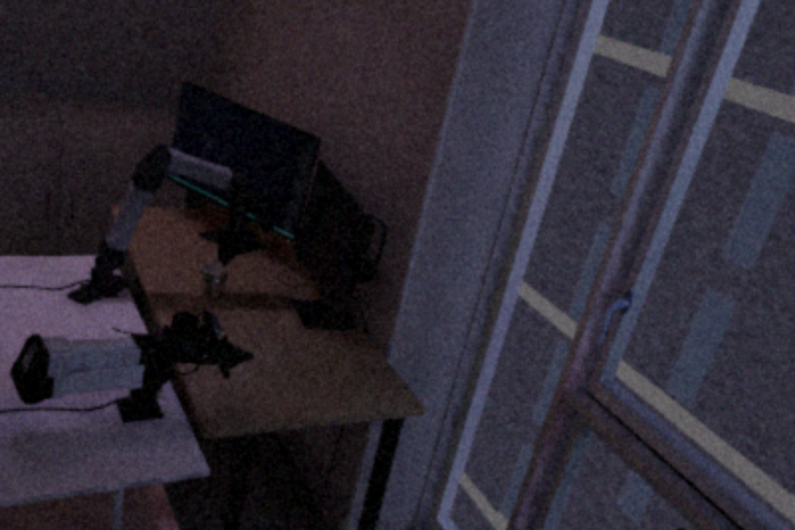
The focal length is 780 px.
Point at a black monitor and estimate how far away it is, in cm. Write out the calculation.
Location: (322, 259)
Edges: (317, 329), (343, 187)
Size in the image = sqrt((343 - 317)^2 + (329 - 187)^2) = 144 px
Actual size ≈ 43.6 cm
Distance = focal length * actual size / size in the image = 780 * 43.6 / 144 = 236.2 cm
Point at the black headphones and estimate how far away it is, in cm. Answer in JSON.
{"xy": [367, 268], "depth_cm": 214.1}
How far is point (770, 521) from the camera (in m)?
1.61
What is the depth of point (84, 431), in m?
1.72
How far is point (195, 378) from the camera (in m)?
1.99
